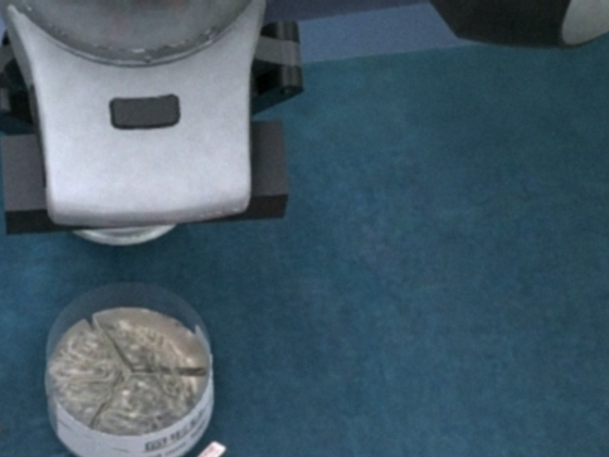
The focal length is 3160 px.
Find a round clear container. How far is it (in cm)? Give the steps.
Pixel: (123, 435)
Edges: (48, 380), (211, 374)
Size in pixels = √((211 − 48)² + (380 − 374)²) = 163 px
Real size ≈ 5.7 cm
Depth = focal length × real size ÷ size in pixels = 3160 × 5.7 ÷ 163 = 110.5 cm
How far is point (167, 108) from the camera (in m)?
0.971
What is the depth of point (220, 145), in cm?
97.4
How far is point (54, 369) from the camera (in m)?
1.119
